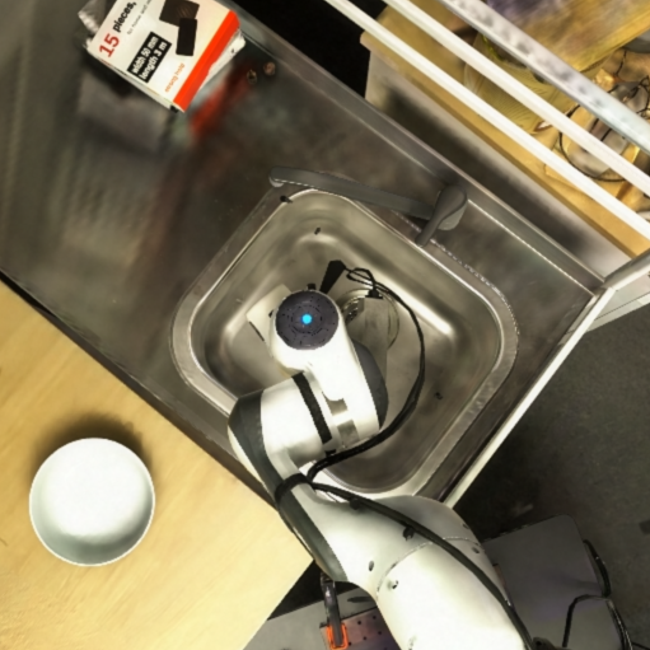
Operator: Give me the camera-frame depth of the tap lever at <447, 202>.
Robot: I'd say 1.3 m.
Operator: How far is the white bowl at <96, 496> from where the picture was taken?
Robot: Its depth is about 1.3 m.
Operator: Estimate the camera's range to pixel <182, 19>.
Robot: Close to 1.4 m.
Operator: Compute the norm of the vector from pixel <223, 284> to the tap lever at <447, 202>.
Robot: My estimate is 0.4 m.
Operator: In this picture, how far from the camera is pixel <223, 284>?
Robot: Looks like 1.4 m.
